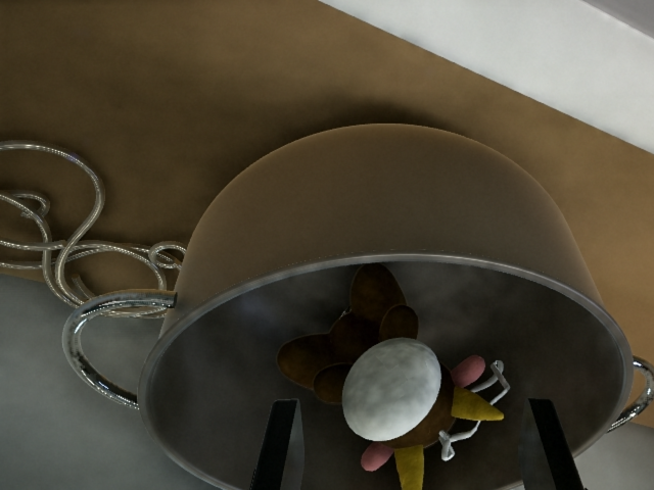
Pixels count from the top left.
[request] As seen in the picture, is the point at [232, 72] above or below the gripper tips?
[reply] above
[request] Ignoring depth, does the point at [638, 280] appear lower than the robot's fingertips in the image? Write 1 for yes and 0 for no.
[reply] 0
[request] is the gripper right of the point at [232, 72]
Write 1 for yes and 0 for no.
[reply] 1
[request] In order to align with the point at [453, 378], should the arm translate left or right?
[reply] right
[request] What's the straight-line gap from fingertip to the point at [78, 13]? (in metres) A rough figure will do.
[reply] 0.12
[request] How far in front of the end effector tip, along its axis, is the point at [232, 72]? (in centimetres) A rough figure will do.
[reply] 3
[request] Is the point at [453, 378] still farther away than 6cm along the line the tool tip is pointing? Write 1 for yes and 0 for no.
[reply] 0
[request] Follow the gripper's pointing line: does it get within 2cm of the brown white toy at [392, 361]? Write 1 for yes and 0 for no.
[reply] 1
